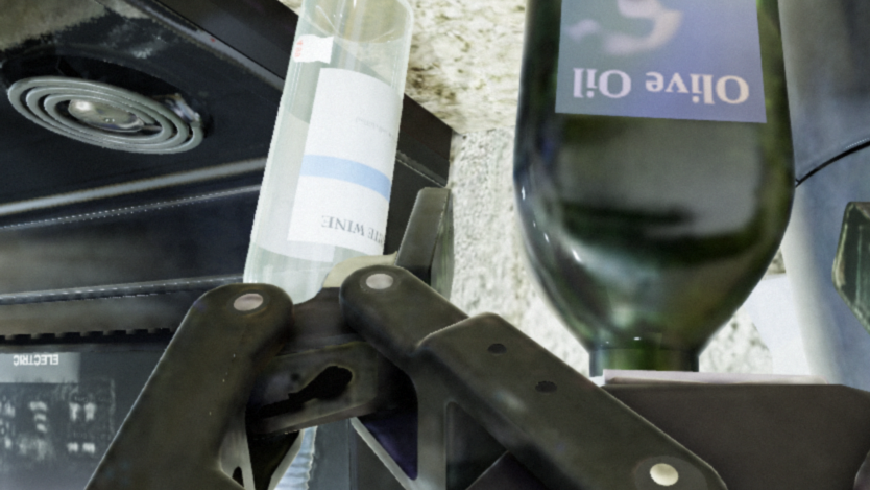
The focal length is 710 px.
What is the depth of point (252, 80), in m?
0.464
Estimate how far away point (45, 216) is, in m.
0.760
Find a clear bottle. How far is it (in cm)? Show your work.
Location: (330, 65)
Edge pixels: (274, 128), (395, 154)
Span in the image = sqrt((395 - 274)^2 + (154 - 128)^2) = 124 px
Actual span ≈ 7.1 cm
Depth = focal length * actual span / span in the image = 710 * 7.1 / 124 = 40.7 cm
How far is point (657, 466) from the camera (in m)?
0.070
